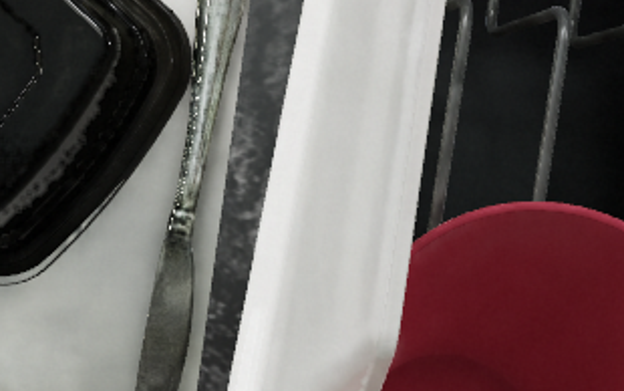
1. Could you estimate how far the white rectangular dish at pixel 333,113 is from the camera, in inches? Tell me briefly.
Its depth is about 7.9 inches.
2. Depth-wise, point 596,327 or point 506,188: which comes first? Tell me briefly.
Pretty sure it's point 596,327.
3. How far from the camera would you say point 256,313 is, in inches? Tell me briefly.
The camera is 7.0 inches from point 256,313.
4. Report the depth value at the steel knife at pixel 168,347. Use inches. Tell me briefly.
It's 22.9 inches away.
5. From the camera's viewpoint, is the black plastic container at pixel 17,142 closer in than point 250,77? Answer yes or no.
No
